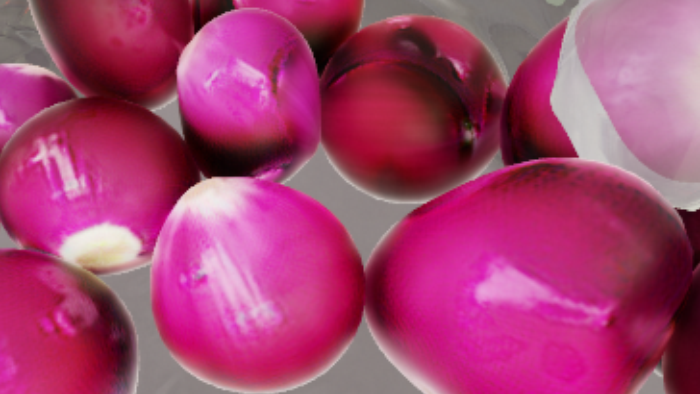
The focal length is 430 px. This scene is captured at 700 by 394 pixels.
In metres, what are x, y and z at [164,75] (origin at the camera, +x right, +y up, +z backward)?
(-0.087, 0.056, -0.185)

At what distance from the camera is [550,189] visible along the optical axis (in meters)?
0.129

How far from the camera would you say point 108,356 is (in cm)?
12.7

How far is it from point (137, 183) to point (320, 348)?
0.088 meters

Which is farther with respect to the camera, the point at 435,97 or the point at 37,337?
the point at 435,97

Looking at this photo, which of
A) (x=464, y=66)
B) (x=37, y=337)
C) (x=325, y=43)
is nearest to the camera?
(x=37, y=337)

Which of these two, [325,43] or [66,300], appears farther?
[325,43]

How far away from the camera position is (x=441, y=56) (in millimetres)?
192

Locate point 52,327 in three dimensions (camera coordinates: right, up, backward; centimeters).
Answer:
(-8.8, -3.9, -11.6)

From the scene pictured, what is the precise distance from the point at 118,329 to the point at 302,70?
0.120m

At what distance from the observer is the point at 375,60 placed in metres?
0.185

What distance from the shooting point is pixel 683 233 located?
0.422 ft

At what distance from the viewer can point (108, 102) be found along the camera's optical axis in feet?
0.539

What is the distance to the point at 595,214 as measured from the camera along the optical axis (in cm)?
12.3

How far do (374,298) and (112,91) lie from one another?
14.2 cm

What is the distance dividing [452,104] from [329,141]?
52 millimetres

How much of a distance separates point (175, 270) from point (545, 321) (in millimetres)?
105

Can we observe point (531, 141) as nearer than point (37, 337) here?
No

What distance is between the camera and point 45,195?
0.139m

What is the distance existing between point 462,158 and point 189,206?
11.1cm

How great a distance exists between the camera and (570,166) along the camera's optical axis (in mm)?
134

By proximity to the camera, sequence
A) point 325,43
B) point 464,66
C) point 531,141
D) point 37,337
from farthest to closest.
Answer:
point 325,43, point 464,66, point 531,141, point 37,337

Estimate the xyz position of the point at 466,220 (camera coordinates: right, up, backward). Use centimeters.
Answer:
(3.2, -0.6, -13.8)
